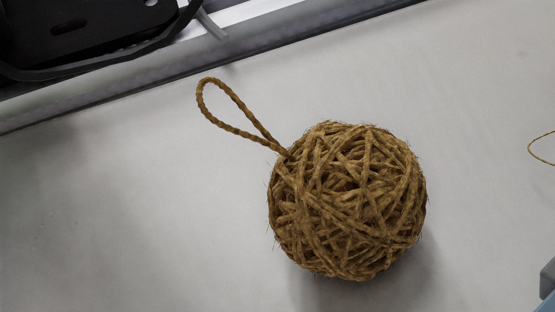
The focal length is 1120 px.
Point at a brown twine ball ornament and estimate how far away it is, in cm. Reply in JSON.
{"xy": [360, 176], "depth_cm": 35.4}
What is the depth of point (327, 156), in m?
0.36
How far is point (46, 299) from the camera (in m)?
0.41
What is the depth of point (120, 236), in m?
0.42
